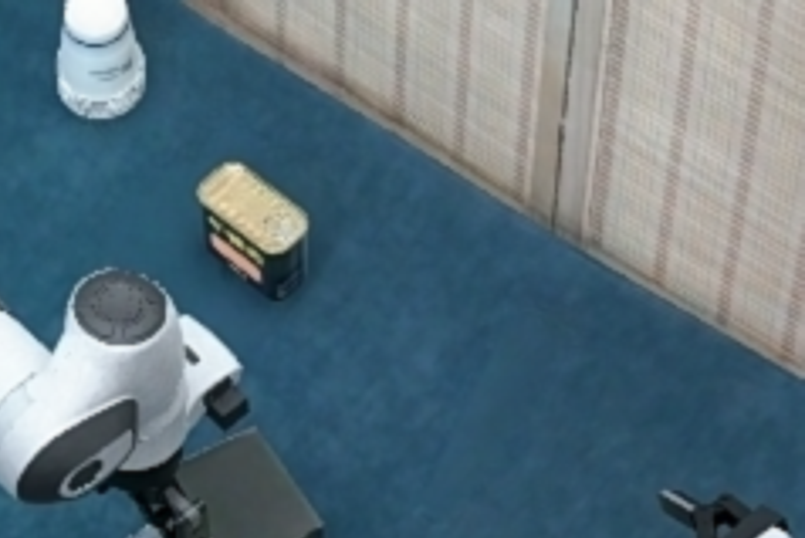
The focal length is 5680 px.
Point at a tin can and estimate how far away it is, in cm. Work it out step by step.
Position in the image: (268, 221)
Edges: (200, 187), (307, 273)
Span in pixels = √((307 − 200)² + (273 − 187)²) = 137 px
True span ≈ 11.7 cm
Depth = focal length × true span ÷ span in pixels = 5680 × 11.7 ÷ 137 = 485.1 cm
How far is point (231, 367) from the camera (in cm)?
426.4
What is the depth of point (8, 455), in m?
4.130
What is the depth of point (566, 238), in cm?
478.3
